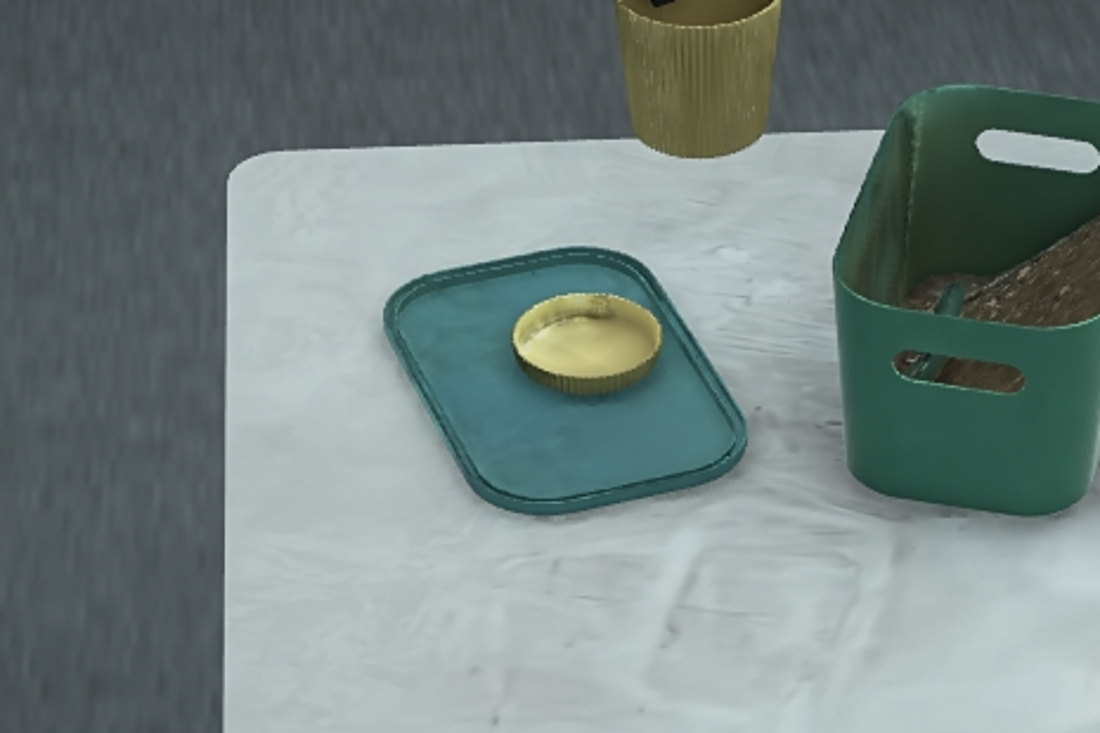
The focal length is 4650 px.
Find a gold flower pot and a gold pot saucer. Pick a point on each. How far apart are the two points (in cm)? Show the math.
Gold flower pot: at (715, 15), depth ≈ 272.1 cm
Gold pot saucer: at (597, 360), depth ≈ 282.7 cm
Difference across the image ≈ 21.6 cm
Depth difference = 282.7 - 272.1 = 10.6 cm
Straight-line distance = √(difference across the image² + depth difference²) = √(21.6² + 10.6²) = 24.1 cm
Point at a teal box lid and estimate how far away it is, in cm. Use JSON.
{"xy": [512, 469], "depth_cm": 273.8}
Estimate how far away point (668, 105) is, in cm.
266.2
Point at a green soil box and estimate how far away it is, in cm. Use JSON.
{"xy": [1056, 433], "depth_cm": 267.3}
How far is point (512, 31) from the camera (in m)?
4.52
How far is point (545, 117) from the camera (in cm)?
439.6
